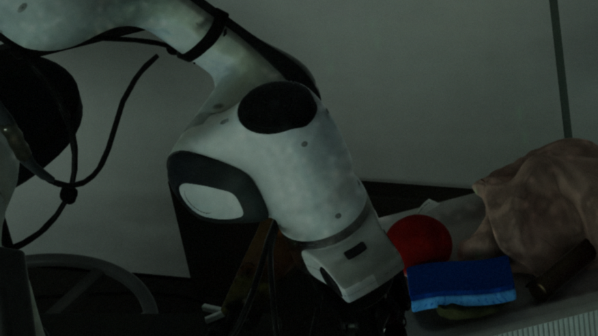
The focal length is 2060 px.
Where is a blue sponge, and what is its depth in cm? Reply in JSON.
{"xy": [488, 286], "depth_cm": 214.2}
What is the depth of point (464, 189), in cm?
352.5
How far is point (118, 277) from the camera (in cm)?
345.3
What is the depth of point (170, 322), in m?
2.533
